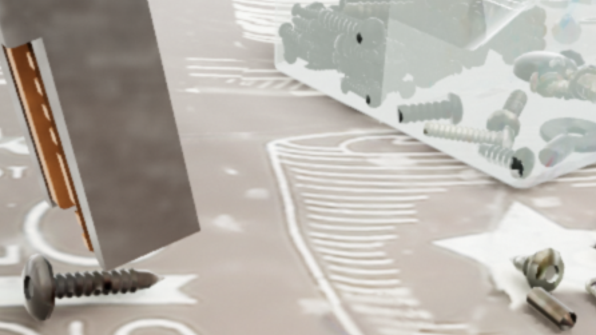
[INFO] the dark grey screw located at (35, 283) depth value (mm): 248
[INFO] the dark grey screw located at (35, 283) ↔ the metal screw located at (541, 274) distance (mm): 85
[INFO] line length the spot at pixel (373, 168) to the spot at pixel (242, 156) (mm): 26
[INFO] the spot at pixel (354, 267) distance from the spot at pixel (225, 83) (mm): 84
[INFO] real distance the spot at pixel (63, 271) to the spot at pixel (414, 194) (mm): 72
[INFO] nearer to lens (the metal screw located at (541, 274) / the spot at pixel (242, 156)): metal screw located at (541, 274)
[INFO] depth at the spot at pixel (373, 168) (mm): 312
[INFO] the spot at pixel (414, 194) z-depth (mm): 302
